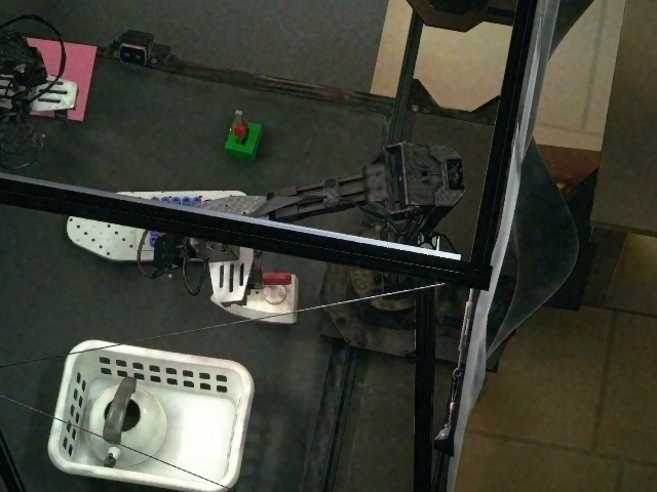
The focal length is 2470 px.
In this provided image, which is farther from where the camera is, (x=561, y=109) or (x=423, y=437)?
(x=561, y=109)

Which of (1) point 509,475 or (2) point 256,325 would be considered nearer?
(2) point 256,325

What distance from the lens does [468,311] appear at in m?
2.922

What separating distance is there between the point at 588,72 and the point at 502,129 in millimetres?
2314

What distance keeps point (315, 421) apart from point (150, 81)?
0.617 metres

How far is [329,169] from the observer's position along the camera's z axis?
3820 mm

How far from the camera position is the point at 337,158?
12.557ft

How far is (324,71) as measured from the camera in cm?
471.6

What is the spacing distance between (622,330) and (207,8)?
101.5cm

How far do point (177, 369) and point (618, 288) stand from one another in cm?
120.1

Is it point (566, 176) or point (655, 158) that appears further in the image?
point (566, 176)

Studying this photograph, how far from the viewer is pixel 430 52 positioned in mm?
4736

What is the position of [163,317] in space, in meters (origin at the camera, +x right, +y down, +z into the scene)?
(-0.249, 0.108, 3.731)

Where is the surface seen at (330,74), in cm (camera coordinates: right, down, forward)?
(0.3, -32.9, 471.4)

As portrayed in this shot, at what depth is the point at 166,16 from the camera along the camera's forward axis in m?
4.757

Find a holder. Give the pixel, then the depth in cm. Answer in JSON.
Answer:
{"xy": [250, 145], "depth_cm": 379.3}

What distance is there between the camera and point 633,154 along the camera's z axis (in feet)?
12.704

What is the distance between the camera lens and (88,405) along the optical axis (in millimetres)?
3675
